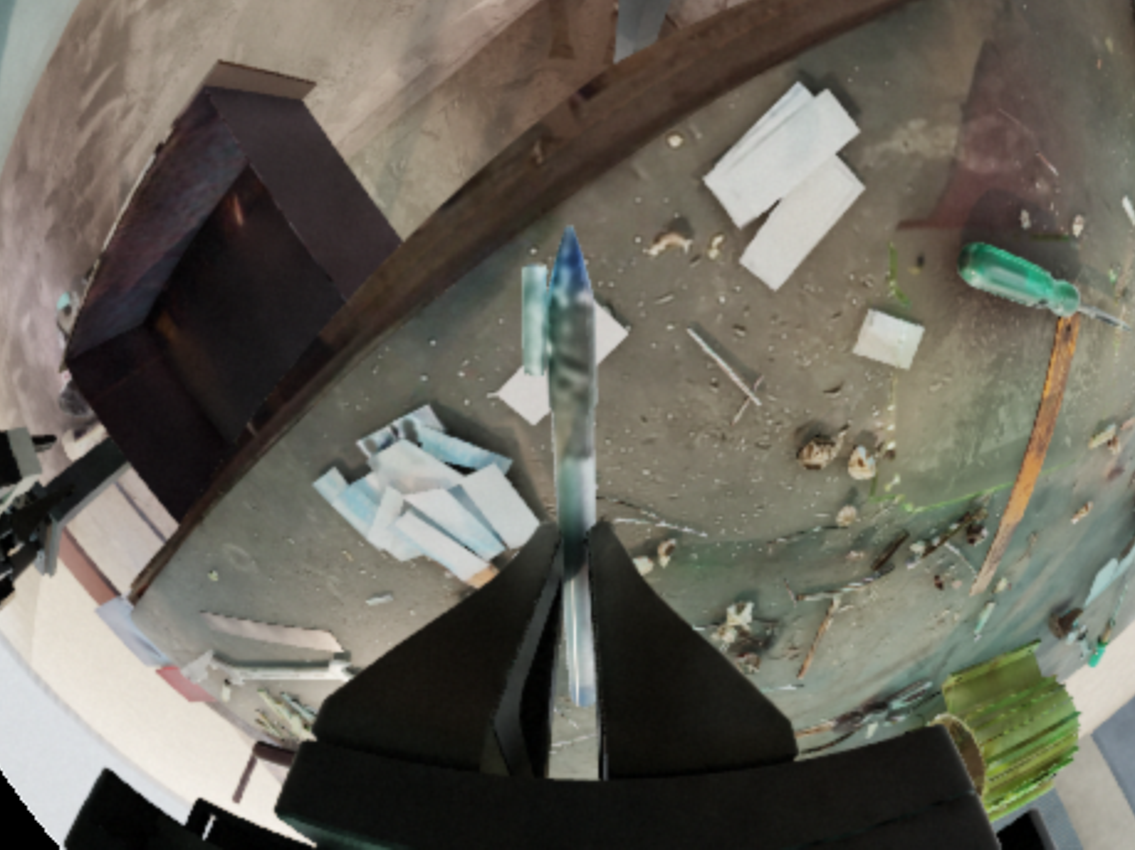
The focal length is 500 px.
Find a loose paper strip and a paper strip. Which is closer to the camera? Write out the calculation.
Loose paper strip: pixel (780, 156), depth: about 16.1 cm
Paper strip: pixel (461, 455), depth: about 20.8 cm
Compare the depths: 16.1 < 20.8
Closer: loose paper strip
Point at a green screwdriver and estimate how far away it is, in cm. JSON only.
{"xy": [995, 280], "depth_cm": 16.0}
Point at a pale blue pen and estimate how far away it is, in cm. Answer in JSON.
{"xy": [552, 332], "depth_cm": 8.7}
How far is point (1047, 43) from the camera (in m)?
0.13
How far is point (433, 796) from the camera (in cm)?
3.0
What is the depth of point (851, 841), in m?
0.02
